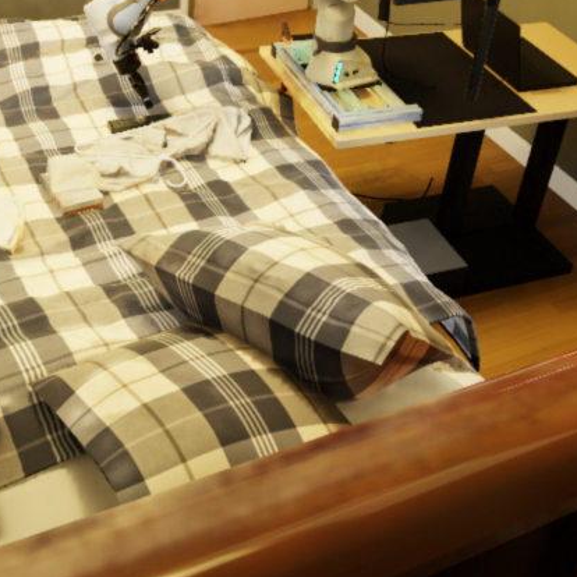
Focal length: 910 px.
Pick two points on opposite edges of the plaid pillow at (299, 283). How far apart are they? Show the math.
True size: about 27.0 cm
Edges: (260, 352), (323, 242)
Apparent size = sqrt((323 - 260)^2 + (352 - 242)^2) = 127 px
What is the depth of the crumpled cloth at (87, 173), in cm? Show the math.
True size: about 28.7 cm
Edges: (48, 173), (159, 173)
Apparent size = 159 - 48 = 111 px
Distance = focal length * true size / apparent size = 910 * 28.7 / 111 = 235.3 cm
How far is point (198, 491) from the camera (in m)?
0.98
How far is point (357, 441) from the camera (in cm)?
104.0
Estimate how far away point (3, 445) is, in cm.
166.8
